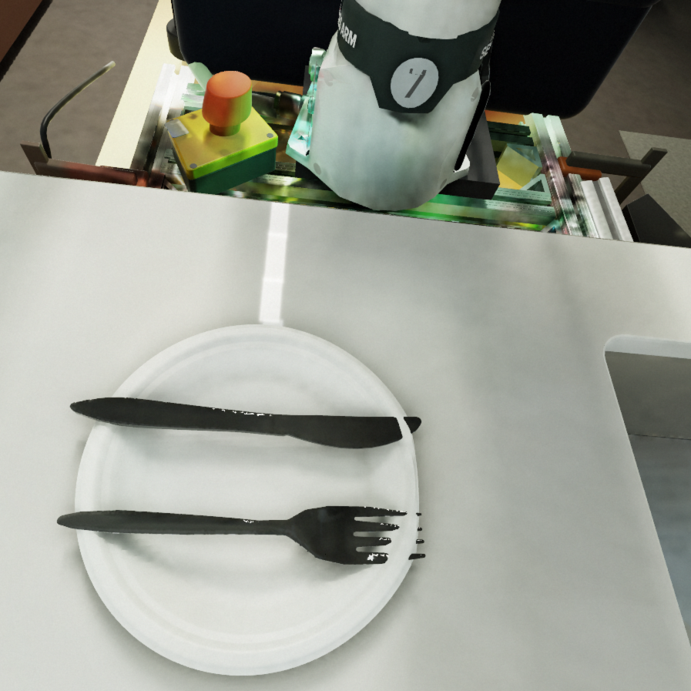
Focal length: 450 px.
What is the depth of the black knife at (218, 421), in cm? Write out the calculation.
Physical span: about 15.0 cm
Edge pixels: (73, 411), (401, 435)
Span in the image = sqrt((401 - 73)^2 + (435 - 411)^2) = 329 px
Distance = focal length * physical span / span in the image = 450 * 15.0 / 329 = 20.5 cm
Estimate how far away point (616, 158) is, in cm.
53.2
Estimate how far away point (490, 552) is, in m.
0.208
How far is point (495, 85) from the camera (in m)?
0.554
